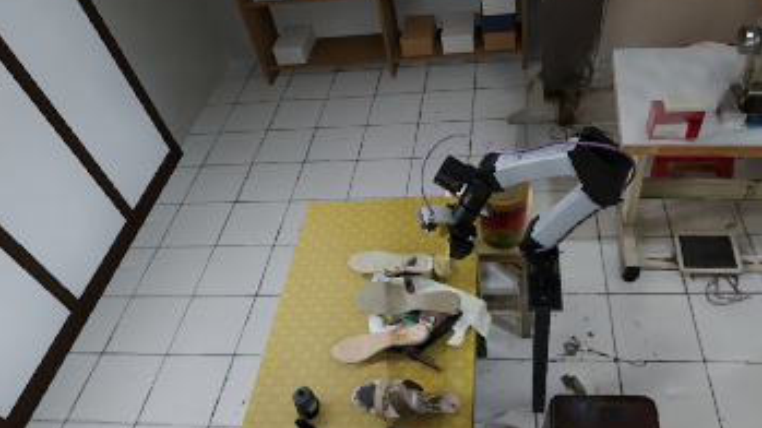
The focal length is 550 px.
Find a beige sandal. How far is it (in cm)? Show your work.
Pixel: (398, 398)
Edge pixels: (354, 401), (460, 401)
Size in the image = 460 - 354 = 106 px
Real size ≈ 23.0 cm
Depth = focal length * real size / size in the image = 550 * 23.0 / 106 = 119.3 cm
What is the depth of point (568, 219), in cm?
112.8
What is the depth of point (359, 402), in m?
1.193
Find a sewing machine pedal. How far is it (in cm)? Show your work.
Pixel: (721, 250)
Edge pixels: (677, 253), (739, 253)
Size in the image = 739 - 677 = 62 px
Real size ≈ 23.3 cm
Depth = focal length * real size / size in the image = 550 * 23.3 / 62 = 206.7 cm
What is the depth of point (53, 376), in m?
2.266
